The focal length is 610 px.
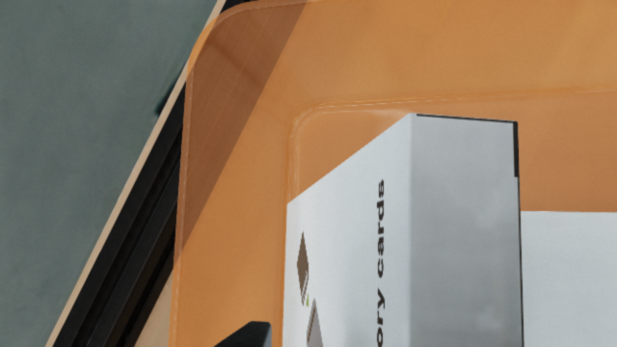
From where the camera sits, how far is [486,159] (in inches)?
3.26

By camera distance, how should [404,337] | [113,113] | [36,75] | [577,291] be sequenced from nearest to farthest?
[404,337]
[577,291]
[113,113]
[36,75]

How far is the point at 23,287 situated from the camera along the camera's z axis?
1.243 m

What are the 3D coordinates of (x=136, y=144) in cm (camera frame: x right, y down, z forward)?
(-34.0, -5.8, 121.1)

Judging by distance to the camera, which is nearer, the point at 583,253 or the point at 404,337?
the point at 404,337

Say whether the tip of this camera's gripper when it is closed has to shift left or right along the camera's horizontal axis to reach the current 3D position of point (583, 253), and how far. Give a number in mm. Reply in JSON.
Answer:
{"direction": "right", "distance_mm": 66}

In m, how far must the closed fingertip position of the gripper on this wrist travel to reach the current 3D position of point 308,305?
0.042

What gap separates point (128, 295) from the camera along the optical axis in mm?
214

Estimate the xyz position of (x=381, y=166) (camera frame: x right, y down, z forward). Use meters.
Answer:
(0.011, -0.001, 0.093)

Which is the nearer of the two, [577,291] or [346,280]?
[346,280]

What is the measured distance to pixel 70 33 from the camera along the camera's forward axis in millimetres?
1313

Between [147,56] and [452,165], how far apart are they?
122.9 centimetres

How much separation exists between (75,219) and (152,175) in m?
1.095

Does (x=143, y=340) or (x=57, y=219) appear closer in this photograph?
(x=143, y=340)

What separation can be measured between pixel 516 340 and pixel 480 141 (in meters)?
0.027

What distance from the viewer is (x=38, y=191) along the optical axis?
1272mm

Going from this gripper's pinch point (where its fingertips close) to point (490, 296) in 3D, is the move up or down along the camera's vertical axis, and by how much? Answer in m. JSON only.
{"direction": "up", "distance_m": 0.017}

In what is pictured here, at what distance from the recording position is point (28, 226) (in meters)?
1.265

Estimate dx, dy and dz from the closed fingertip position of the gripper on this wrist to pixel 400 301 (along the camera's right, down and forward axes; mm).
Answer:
(2, -16, -25)

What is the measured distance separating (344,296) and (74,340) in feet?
0.478

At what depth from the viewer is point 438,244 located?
8.0cm

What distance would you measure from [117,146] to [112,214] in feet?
3.372

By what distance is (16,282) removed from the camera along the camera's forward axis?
49.25 inches

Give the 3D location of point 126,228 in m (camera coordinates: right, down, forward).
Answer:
(-0.065, 0.020, 0.218)

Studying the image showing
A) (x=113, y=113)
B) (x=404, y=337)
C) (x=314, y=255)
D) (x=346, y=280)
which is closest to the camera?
(x=404, y=337)

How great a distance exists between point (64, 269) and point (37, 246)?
0.086m

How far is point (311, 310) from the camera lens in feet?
0.464
